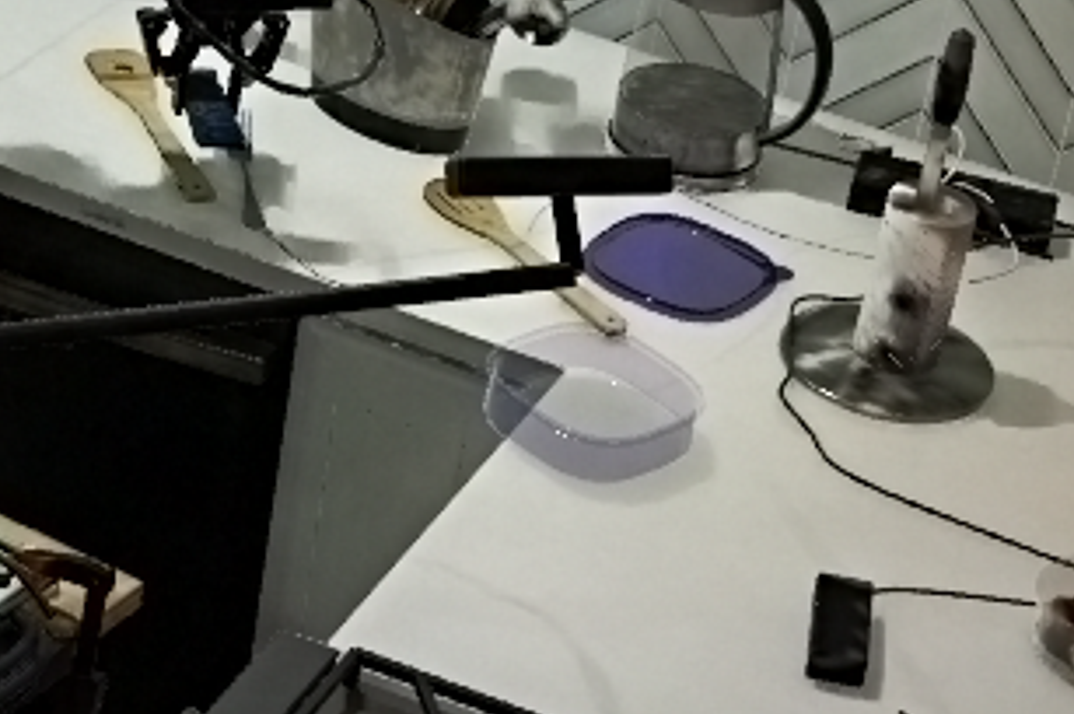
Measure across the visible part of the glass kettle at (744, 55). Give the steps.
True span ~ 19.7 cm
Edges: (634, 24), (828, 79)
Span in the image = sqrt((828 - 634)**2 + (79 - 24)**2) = 202 px
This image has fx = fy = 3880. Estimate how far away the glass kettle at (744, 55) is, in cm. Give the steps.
Distance from the camera = focal length * true span / span in the image = 3880 * 19.7 / 202 = 378.4 cm
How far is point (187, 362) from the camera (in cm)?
362.5
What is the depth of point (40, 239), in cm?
368.3
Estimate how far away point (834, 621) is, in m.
3.18
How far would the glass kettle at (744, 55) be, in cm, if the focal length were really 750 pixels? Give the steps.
Distance from the camera = focal length * true span / span in the image = 750 * 19.7 / 202 = 73.1 cm
